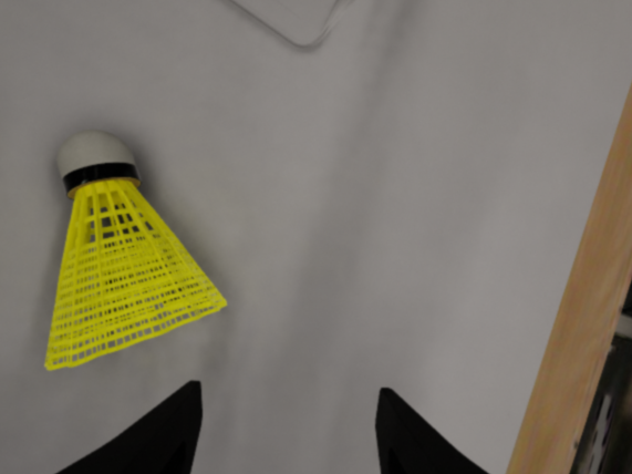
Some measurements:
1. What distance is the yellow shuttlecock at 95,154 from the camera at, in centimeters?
12.2 cm
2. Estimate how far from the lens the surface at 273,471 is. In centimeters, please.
18.7 cm
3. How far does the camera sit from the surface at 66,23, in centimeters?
13.6 cm
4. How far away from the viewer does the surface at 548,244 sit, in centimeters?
23.0 cm
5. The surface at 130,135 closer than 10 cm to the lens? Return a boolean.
false
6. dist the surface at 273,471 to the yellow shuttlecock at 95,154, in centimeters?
17.2 cm
